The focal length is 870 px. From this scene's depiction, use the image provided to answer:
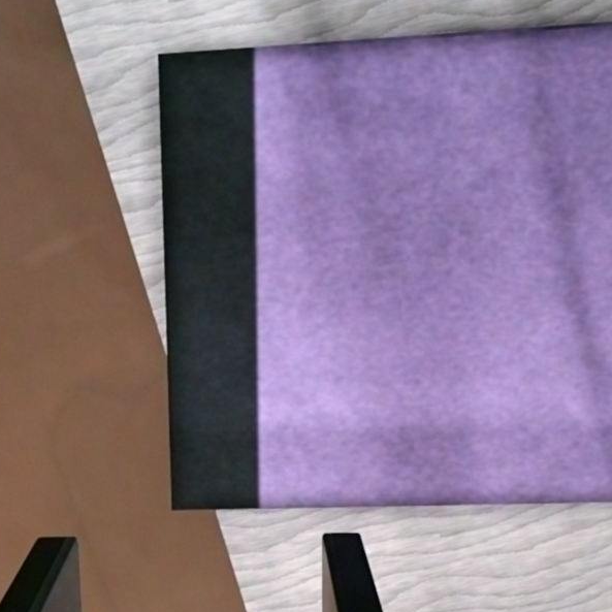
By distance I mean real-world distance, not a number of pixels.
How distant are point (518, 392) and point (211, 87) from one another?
11.6 cm

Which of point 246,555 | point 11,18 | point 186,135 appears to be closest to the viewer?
point 186,135

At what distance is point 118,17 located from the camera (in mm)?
220

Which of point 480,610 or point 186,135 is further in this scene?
point 480,610

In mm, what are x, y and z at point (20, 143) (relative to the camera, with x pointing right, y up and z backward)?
(-103, 58, -310)

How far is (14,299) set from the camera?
320 mm

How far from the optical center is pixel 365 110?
22.3cm

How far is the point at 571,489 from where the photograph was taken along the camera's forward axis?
0.804 feet

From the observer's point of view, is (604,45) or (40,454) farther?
(40,454)

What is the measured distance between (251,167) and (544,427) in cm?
10.7

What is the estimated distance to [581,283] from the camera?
235 mm

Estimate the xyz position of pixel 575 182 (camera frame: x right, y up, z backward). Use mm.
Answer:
(70, 32, -230)

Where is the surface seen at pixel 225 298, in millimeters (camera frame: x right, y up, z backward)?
(-21, 2, -230)

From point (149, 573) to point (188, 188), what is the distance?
7.22 inches

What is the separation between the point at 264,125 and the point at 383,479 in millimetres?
101

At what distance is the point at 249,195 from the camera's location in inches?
8.86

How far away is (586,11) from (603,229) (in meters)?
0.056

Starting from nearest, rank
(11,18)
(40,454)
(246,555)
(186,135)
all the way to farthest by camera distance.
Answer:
(186,135) < (246,555) < (11,18) < (40,454)

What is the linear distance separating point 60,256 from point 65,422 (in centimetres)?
6.4

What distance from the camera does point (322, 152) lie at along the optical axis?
22.4 centimetres

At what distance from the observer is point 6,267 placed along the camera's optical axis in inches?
12.51

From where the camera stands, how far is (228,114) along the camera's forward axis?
22.1cm
